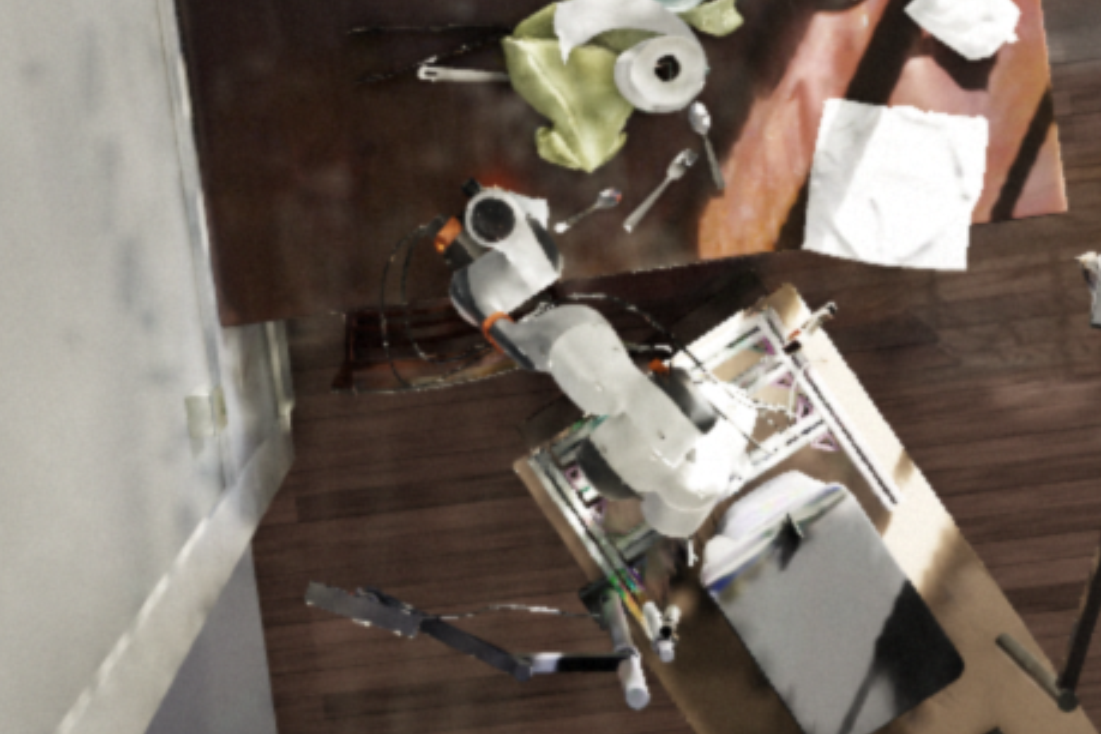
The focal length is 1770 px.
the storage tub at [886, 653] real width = 0.29 m
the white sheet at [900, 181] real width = 0.29 m
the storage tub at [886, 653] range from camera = 2.93 m
